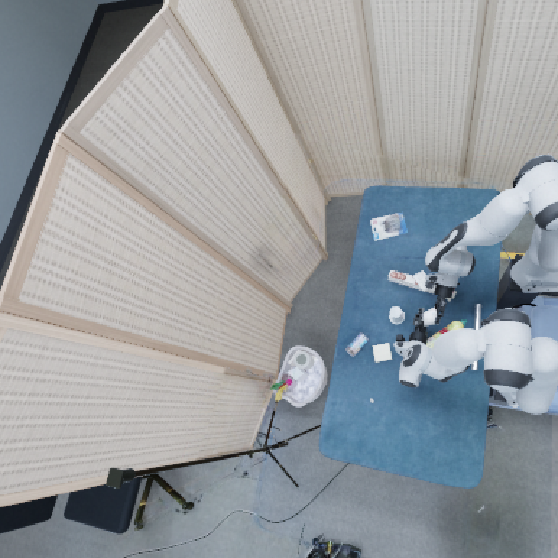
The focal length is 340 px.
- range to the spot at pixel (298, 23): 1.68 metres
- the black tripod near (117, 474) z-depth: 1.07 metres
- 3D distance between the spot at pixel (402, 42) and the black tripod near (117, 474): 2.00 metres
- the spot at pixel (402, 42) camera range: 1.59 metres
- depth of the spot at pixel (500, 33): 1.36 metres
